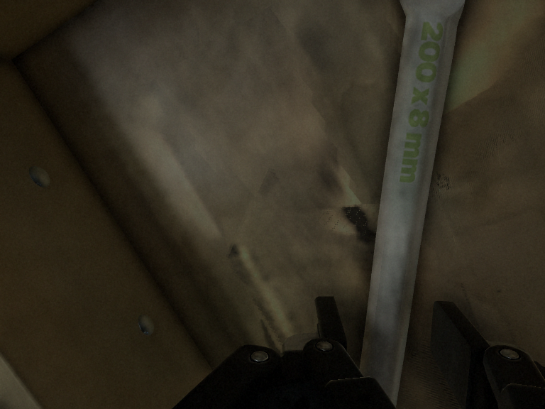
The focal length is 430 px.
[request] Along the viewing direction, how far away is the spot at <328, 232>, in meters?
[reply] Its depth is about 0.171 meters.
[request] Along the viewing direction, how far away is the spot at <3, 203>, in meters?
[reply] Its depth is about 0.123 meters.
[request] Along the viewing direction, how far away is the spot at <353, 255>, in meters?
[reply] Its depth is about 0.172 meters.
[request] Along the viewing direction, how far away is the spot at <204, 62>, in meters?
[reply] Its depth is about 0.160 meters.
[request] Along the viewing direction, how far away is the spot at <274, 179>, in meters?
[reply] Its depth is about 0.168 meters.
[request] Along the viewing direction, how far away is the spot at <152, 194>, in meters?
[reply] Its depth is about 0.172 meters.
